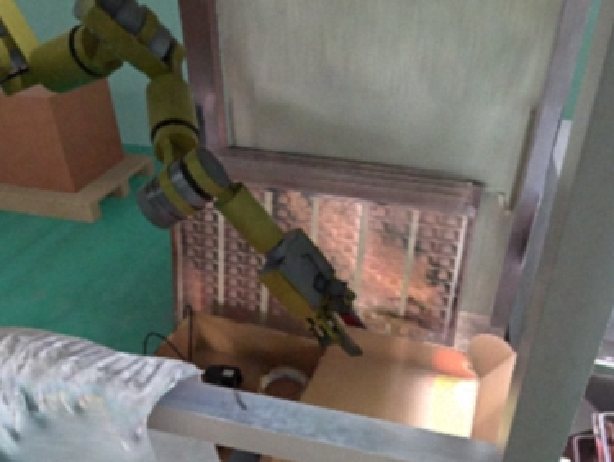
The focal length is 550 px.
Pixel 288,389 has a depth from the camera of 93.9 cm.
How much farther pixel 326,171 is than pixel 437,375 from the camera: 16.2 cm.
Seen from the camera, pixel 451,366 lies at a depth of 84.6 cm.
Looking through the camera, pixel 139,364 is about 47.7 cm away.
